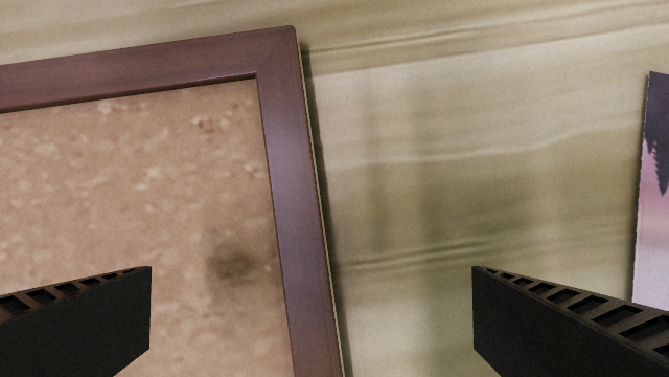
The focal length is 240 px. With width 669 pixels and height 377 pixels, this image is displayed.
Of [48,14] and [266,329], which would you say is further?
[48,14]

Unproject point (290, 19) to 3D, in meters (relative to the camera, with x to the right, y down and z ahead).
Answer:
(-0.028, -0.106, 0.149)

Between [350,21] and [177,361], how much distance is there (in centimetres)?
21.8

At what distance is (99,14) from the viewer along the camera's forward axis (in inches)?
5.87

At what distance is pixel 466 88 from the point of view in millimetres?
147

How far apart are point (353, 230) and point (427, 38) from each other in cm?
12.8

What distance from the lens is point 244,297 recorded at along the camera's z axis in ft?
0.416

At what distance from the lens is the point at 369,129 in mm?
146

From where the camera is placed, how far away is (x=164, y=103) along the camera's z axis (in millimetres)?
131

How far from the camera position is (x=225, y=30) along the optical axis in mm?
149

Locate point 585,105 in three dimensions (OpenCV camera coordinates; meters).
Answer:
(0.155, -0.051, 0.147)

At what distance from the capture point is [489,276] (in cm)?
7.1

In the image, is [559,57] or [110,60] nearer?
[110,60]

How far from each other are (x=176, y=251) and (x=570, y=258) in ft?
0.745

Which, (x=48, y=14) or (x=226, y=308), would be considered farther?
(x=48, y=14)

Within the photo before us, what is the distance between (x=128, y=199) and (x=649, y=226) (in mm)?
298

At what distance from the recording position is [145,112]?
0.429ft

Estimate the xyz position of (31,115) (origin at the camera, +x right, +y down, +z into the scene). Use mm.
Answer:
(-166, -40, 131)

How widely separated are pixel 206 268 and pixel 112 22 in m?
0.164

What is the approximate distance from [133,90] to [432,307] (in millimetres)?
207

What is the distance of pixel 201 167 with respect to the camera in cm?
13.0
